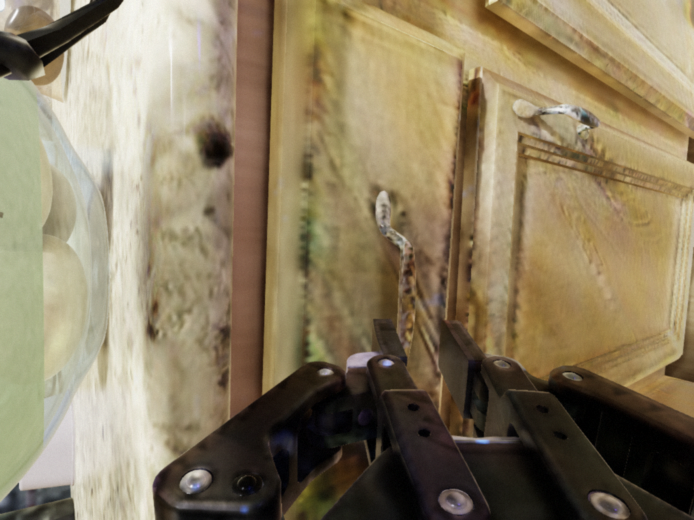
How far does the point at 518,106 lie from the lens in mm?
314

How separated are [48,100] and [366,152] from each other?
0.642 metres

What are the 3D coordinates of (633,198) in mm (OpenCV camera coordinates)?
(348, -74, 502)

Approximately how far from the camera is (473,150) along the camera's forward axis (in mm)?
307

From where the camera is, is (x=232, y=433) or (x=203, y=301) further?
(x=203, y=301)

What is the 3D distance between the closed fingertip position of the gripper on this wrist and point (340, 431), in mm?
63

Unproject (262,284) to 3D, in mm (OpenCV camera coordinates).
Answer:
(-45, 13, 222)

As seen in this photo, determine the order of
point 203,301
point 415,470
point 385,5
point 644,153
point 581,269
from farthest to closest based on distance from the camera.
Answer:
1. point 644,153
2. point 581,269
3. point 385,5
4. point 203,301
5. point 415,470

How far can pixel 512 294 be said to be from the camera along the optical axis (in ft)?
1.158

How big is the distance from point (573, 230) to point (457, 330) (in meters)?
0.319

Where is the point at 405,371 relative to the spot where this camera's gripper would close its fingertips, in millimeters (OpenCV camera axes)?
(-11, -2, -52)

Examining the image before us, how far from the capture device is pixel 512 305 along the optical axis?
354 mm

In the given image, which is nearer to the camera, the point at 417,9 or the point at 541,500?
the point at 541,500

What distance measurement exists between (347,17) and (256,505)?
21.2 cm

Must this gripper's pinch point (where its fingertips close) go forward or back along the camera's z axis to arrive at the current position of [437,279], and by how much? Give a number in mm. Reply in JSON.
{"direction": "forward", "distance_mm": 96}

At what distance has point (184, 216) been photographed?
14.7 cm

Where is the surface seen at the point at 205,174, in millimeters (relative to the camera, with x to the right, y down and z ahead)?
(-51, -31, 149)

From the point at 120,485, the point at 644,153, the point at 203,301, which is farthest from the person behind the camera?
the point at 644,153

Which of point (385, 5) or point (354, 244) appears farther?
point (385, 5)

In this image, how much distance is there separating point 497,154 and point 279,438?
0.276 metres

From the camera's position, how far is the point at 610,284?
481 mm

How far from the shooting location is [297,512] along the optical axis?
0.709ft

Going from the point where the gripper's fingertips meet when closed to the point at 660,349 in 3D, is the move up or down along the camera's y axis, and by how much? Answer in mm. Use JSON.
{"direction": "down", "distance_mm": 93}

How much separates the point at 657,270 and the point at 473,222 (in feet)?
1.431

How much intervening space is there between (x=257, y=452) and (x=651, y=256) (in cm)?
64.1

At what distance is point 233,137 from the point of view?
0.160 meters

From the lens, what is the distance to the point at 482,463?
0.285 ft
